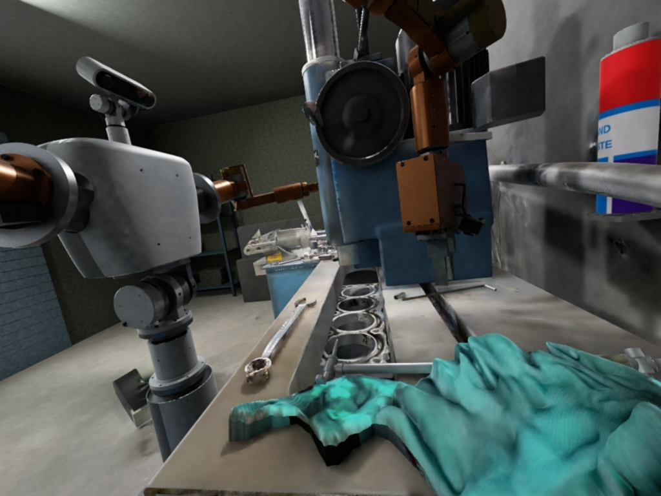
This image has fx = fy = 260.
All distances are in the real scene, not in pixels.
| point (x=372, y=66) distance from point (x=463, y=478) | 50 centimetres |
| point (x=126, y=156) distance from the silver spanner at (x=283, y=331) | 50 centimetres |
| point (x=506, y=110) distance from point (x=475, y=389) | 39 centimetres |
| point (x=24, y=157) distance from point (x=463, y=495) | 66 centimetres |
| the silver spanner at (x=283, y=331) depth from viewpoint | 36 centimetres |
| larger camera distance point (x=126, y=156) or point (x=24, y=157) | Point (x=126, y=156) |
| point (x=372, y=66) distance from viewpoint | 42 centimetres |
